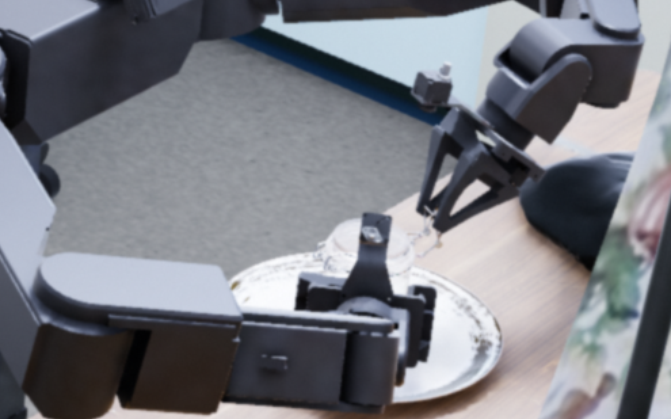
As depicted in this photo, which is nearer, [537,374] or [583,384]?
[583,384]

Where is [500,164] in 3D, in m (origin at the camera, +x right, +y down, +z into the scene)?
(0.147, -0.040, 3.252)

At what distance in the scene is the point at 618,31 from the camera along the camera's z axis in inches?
127.42

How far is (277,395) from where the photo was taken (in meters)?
2.990

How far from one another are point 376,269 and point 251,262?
2032mm

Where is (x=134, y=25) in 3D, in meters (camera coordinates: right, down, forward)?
(-0.184, -0.169, 3.351)

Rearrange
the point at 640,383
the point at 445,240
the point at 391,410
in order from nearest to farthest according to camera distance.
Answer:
the point at 640,383, the point at 391,410, the point at 445,240

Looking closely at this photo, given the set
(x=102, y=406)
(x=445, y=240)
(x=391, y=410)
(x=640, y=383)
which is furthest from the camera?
(x=445, y=240)

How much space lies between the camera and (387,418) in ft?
10.466

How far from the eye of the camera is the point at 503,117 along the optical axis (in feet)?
10.571

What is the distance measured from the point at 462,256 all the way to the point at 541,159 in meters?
0.233

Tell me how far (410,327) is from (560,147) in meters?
0.554

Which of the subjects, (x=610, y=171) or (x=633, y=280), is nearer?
(x=633, y=280)

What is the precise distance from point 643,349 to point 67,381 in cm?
84.7

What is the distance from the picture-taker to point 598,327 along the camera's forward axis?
221.5 cm

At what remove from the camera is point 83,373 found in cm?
290.6

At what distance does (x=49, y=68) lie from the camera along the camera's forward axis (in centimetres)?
325.9

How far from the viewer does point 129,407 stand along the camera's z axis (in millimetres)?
2963

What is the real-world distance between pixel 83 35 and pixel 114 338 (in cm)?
46.6

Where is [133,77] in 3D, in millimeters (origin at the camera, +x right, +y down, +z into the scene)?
(-187, -122, 3381)

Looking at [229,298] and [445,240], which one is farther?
[445,240]

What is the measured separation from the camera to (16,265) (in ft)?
9.672

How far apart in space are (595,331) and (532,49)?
3.384 feet
